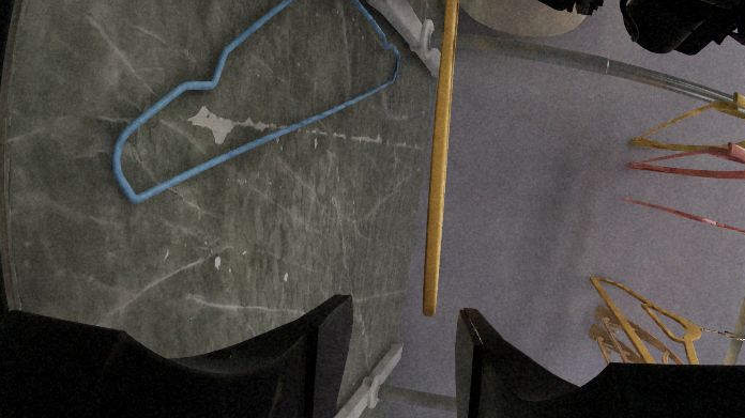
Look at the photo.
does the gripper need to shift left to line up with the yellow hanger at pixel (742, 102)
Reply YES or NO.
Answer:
NO
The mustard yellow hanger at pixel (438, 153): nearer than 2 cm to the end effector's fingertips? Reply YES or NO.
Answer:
NO
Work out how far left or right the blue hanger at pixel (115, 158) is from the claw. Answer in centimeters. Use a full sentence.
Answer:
The lateral shift required before the jaws line up with the blue hanger at pixel (115, 158) is 12.5 cm to the left.
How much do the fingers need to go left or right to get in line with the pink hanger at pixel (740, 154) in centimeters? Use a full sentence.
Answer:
With respect to the gripper tips, the lateral displacement of the pink hanger at pixel (740, 154) is 26.9 cm to the right.
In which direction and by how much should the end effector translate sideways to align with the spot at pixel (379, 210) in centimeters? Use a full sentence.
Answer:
The side-to-side move that centers the gripper on the spot at pixel (379, 210) is 6.4 cm to the left.
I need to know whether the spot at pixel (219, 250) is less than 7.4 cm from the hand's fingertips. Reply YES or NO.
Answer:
NO
